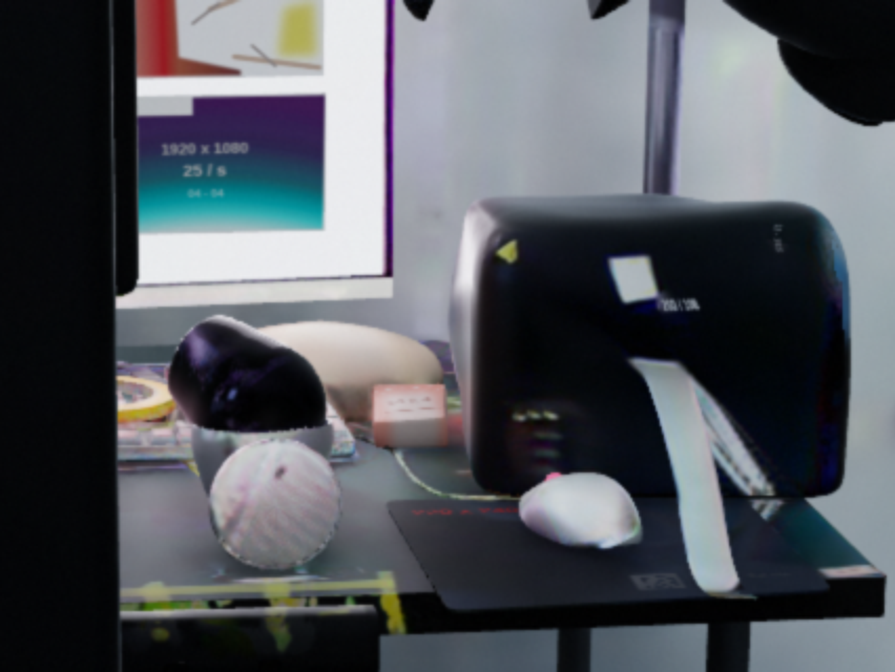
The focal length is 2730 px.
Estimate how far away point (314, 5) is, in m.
1.963
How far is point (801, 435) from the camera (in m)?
1.760
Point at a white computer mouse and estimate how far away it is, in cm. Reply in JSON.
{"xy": [591, 498], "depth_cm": 165.4}
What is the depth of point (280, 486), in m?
1.599
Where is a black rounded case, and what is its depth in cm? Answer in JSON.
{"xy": [702, 311], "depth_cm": 174.3}
